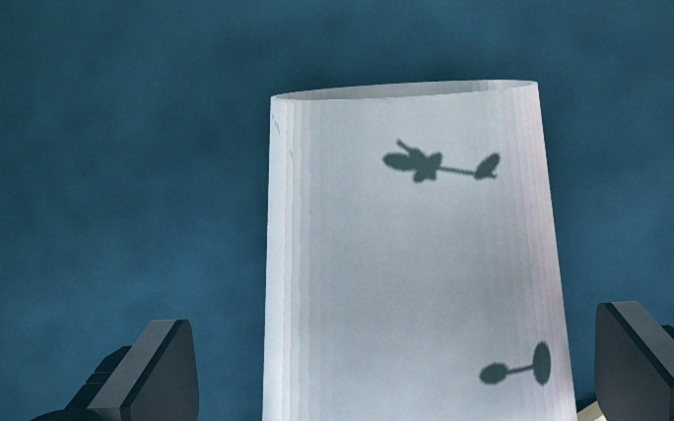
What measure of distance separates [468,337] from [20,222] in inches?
4.82

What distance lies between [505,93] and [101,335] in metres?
0.129

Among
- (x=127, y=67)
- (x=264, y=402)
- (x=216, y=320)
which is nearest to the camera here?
(x=264, y=402)

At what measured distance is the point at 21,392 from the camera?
0.211 metres

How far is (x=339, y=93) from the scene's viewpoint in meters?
0.174

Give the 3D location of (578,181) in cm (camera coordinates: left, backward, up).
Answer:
(-5.9, -18.4, 0.7)

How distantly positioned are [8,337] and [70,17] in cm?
8.8

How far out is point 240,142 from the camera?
0.185 metres

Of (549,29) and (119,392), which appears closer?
(119,392)

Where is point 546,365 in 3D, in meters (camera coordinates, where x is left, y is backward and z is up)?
(-0.039, -0.140, -0.029)

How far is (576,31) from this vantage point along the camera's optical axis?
6.78 inches

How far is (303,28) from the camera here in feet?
0.574

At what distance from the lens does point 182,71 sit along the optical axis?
17.9 cm

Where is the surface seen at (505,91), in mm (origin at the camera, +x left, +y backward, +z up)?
(-29, -131, 21)

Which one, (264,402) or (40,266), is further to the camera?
(40,266)

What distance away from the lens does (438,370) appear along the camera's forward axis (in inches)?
5.15

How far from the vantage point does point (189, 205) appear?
190 mm

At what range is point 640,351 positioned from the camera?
0.121 metres

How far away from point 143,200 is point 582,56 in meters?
0.112

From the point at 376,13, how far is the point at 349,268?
69mm

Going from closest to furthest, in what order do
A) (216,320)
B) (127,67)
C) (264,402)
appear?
(264,402), (127,67), (216,320)

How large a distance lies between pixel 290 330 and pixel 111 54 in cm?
8.2
